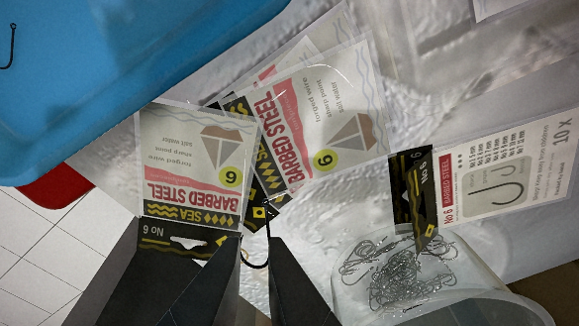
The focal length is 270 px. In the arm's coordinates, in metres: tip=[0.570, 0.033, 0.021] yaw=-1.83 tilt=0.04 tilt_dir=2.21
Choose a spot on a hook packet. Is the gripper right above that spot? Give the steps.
Hook packet: pixel (504, 158)
Spot straight below the gripper: (259, 151)
Gap right in the image ≈ 0.150 m
Gap up in the image ≈ -0.006 m
Image right, in the arm's axes = (cos(yaw), sin(yaw)) = (cos(-1.83), sin(-1.83)) = (-0.256, -0.967)
Image up, in the arm's axes = (-sin(yaw), cos(yaw)) = (0.967, -0.256)
Move = gap right * image right + gap up * image up = 0.150 * (-0.256, -0.967) + (-0.006) * (0.967, -0.256) = (-0.044, -0.144) m
Target = tip + move = (0.570, 0.033) + (-0.044, -0.144) = (0.526, -0.111) m
Distance to move = sqrt((-0.044)^2 + (-0.144)^2) = 0.151 m
Lined up (within 0.02 m)? 0.151 >= 0.02, so no
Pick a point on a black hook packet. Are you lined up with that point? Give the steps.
Black hook packet: pixel (408, 156)
Spot straight below the gripper: (259, 151)
Gap right in the image ≈ 0.094 m
Gap up in the image ≈ -0.007 m
Image right, in the arm's axes = (cos(yaw), sin(yaw)) = (cos(-1.83), sin(-1.83)) = (-0.256, -0.967)
Image up, in the arm's axes = (-sin(yaw), cos(yaw)) = (0.967, -0.256)
Move = gap right * image right + gap up * image up = 0.094 * (-0.256, -0.967) + (-0.007) * (0.967, -0.256) = (-0.031, -0.089) m
Target = tip + move = (0.570, 0.033) + (-0.031, -0.089) = (0.539, -0.056) m
Distance to move = sqrt((-0.031)^2 + (-0.089)^2) = 0.094 m
Lined up (within 0.02 m)? 0.094 >= 0.02, so no
